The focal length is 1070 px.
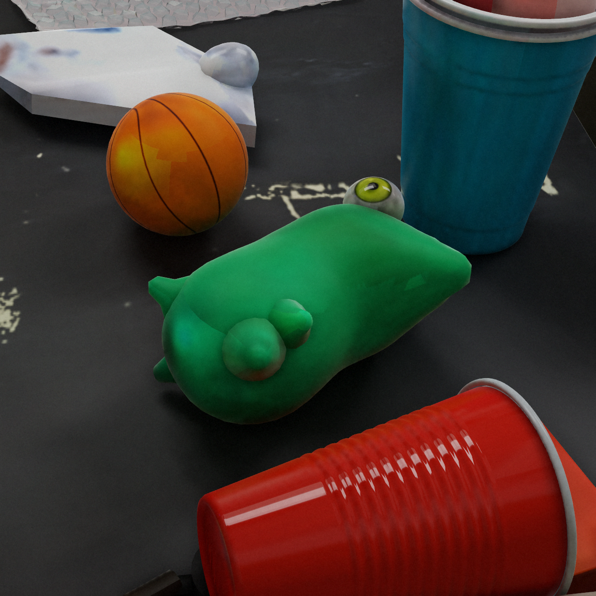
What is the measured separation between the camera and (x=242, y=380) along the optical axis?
1.209 ft

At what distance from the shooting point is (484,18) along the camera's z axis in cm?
40.7

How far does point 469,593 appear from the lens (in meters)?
0.315

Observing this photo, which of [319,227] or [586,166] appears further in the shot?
[586,166]

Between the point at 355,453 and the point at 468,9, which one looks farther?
the point at 468,9

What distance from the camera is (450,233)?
492 millimetres

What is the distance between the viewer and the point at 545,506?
31.3 centimetres

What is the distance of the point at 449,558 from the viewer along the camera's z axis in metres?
0.307

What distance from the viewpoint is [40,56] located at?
0.548 meters

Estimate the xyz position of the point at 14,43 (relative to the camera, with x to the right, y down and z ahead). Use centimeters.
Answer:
(-14.7, -13.2, 55.6)

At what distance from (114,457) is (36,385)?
0.048 metres

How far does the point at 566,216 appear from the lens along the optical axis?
1.738 feet

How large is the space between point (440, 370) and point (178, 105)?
6.18 inches

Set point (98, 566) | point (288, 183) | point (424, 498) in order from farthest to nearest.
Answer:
1. point (288, 183)
2. point (98, 566)
3. point (424, 498)

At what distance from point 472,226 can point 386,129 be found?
11.0 centimetres

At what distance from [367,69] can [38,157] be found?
7.92 inches

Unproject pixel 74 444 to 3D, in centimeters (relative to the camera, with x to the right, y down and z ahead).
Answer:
(-8.3, 5.4, 39.7)
